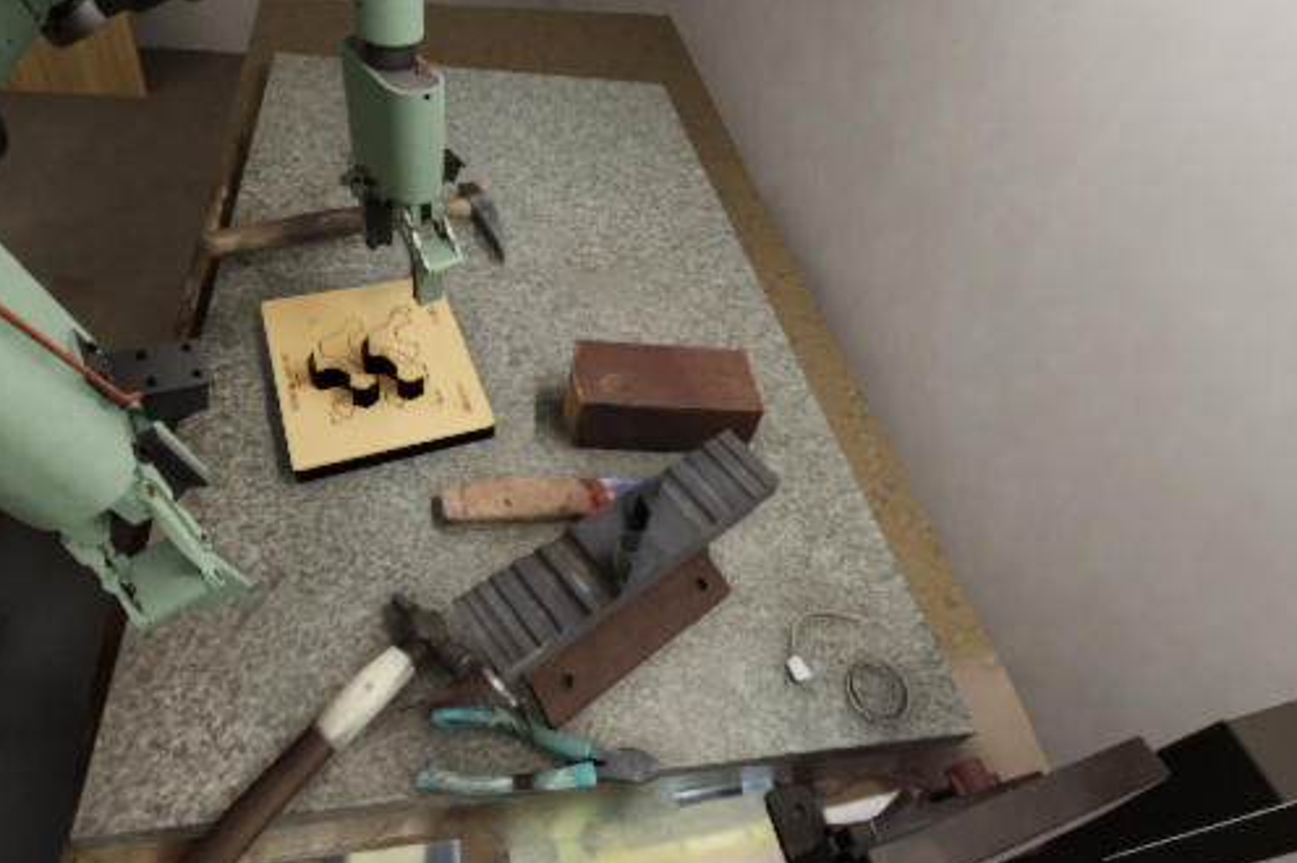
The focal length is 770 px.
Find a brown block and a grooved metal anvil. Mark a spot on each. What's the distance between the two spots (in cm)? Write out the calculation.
Brown block: pixel (618, 377), depth ≈ 66.1 cm
Grooved metal anvil: pixel (547, 621), depth ≈ 46.0 cm
Gap across the image ≈ 15.1 cm
Depth gap = 66.1 − 46.0 = 20.1 cm
Distance = √(gap across the image² + depth gap²) = √(15.1² + 20.1²) = 25.1 cm
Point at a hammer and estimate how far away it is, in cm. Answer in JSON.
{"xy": [294, 226], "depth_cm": 79.1}
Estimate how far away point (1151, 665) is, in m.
0.51
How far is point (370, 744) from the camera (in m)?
0.50
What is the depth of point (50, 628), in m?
1.04
